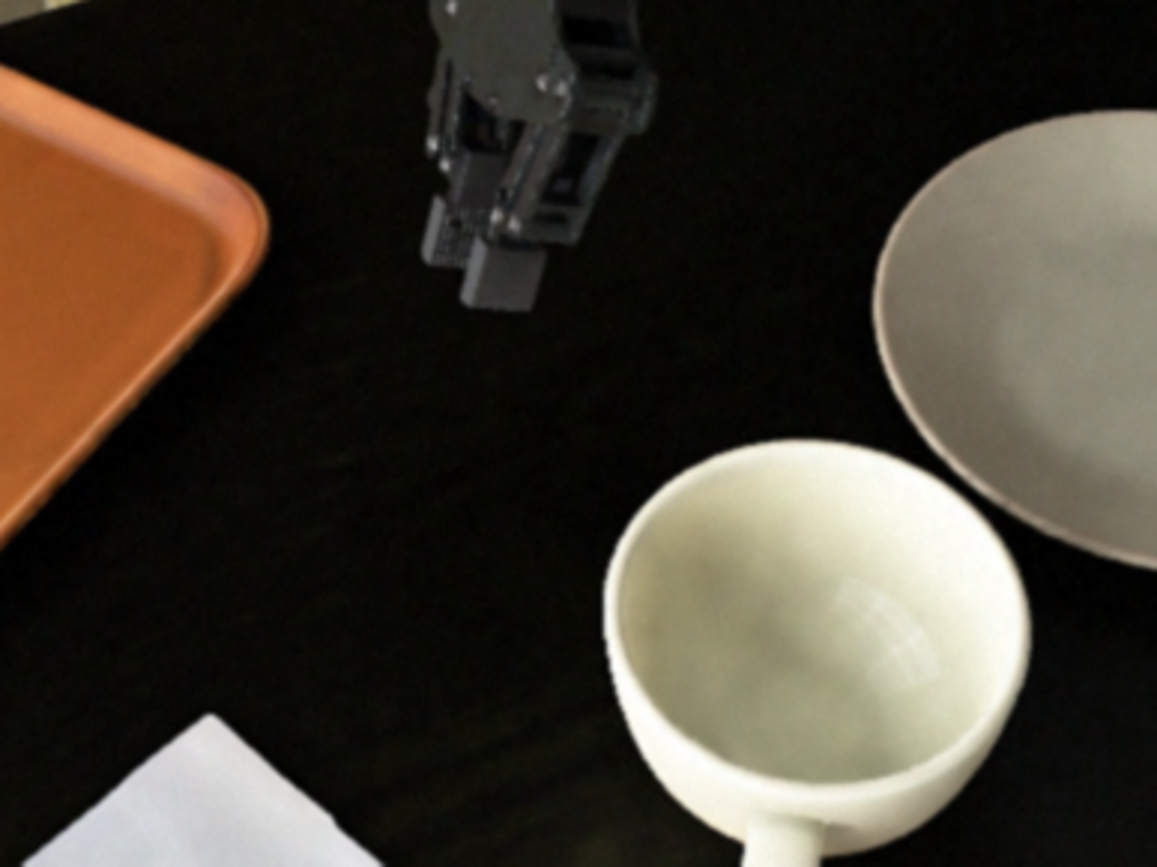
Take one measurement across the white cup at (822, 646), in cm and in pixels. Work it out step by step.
True size ≈ 10.4 cm
Endpoints: (726, 454), (914, 831)
Apparent size = √((914 − 726)² + (831 − 454)²) = 421 px
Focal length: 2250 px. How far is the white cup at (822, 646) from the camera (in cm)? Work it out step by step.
Distance = focal length × true size / apparent size = 2250 × 10.4 / 421 = 55.6 cm
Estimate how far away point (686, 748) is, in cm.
52.3
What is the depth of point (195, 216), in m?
0.724
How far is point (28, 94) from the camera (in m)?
0.749
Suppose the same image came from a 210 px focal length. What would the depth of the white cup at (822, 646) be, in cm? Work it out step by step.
Distance = focal length × true size / apparent size = 210 × 10.4 / 421 = 5.2 cm
